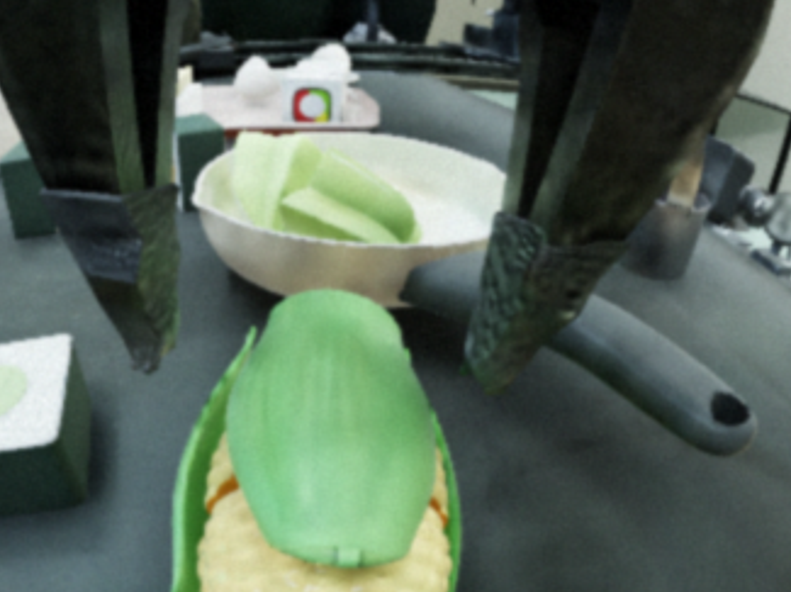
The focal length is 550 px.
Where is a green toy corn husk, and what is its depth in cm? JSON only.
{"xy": [307, 388], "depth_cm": 7.5}
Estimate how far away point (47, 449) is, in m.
0.10
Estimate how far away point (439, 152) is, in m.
0.22
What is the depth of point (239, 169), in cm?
18.8
